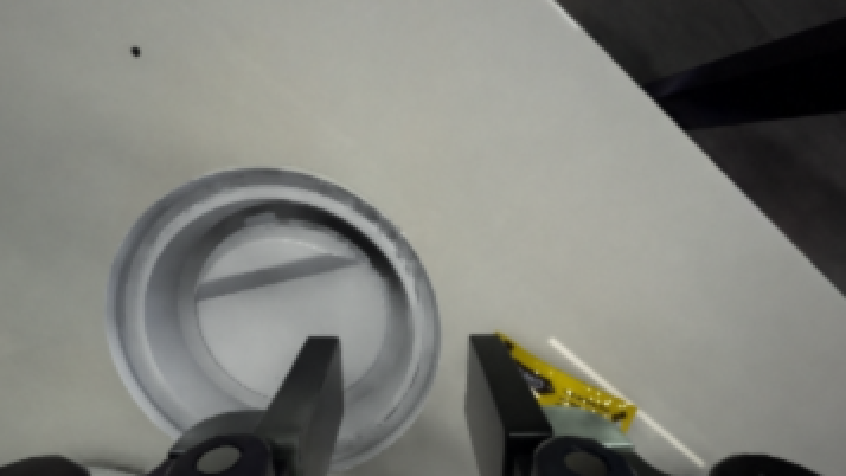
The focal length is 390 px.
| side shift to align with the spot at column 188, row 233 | Left 0.06 metres. |
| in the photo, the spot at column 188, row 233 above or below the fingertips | Above. |
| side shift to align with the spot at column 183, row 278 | Left 0.07 metres. |
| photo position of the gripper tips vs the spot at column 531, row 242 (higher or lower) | Lower. |
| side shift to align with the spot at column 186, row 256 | Left 0.07 metres. |
